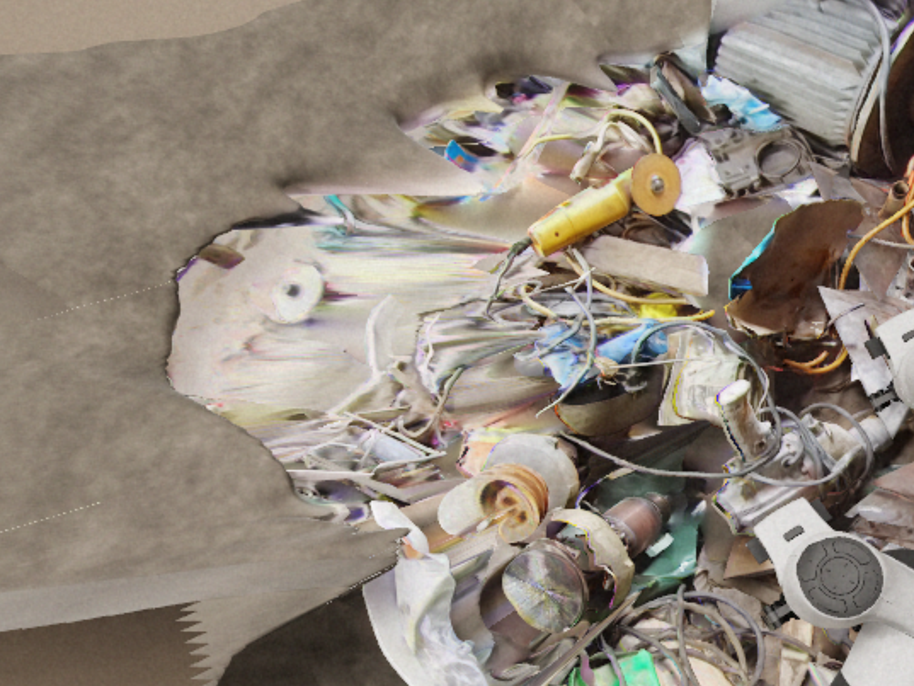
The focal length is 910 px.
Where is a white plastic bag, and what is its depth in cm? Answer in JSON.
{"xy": [409, 620], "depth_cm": 125.4}
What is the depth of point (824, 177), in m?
1.427
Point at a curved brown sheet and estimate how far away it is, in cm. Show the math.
Location: (773, 269)
Edges: (765, 336), (812, 202)
Size in pixels = sqrt((812 - 765)**2 + (336 - 202)**2) = 142 px
Real size ~ 20.1 cm
Distance = focal length * real size / size in pixels = 910 * 20.1 / 142 = 128.8 cm
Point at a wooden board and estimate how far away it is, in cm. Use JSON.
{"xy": [662, 273], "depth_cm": 148.6}
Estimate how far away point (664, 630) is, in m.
1.299
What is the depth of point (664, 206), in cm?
156.8
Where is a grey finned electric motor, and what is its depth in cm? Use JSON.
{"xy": [811, 29], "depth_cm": 140.6}
